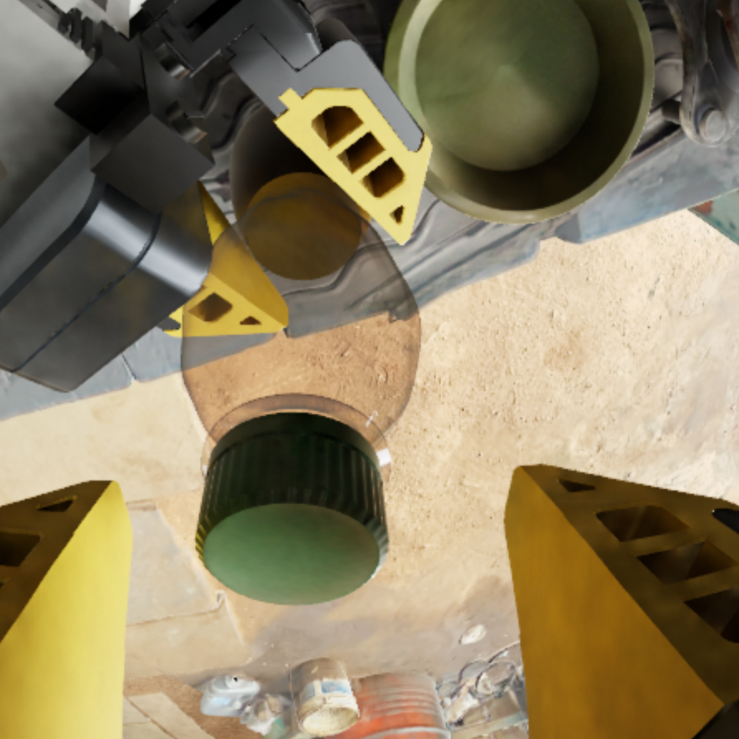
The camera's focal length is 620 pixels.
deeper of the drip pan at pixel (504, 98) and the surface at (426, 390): the surface at (426, 390)
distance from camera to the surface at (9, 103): 6.2cm
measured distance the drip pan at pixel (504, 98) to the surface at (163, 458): 147.9cm
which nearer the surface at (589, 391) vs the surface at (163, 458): the surface at (163, 458)
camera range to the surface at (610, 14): 23.6cm
